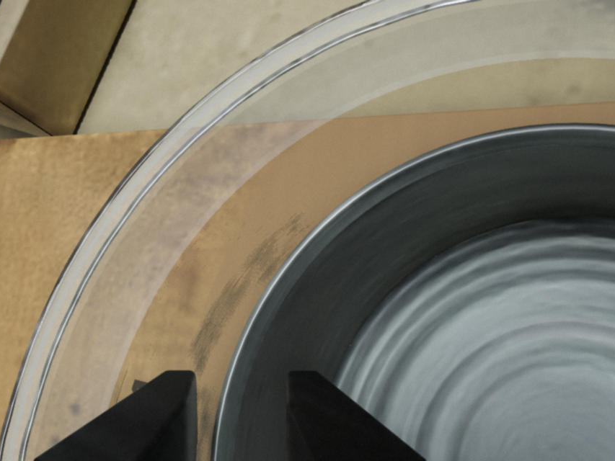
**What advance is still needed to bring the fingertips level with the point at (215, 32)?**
Around 0.115m forward.

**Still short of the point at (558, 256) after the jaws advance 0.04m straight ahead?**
no

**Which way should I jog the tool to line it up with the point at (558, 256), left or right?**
Right, no doubt.

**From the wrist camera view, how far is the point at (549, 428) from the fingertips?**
About 0.048m straight-line.

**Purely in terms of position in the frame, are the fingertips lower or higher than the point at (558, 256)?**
The fingertips are lower in the frame.

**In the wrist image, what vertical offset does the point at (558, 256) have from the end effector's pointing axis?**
Estimate: 0.013m up.

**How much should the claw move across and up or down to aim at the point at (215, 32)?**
Move 0.010m to the left and 0.041m up to align with the point at (215, 32).

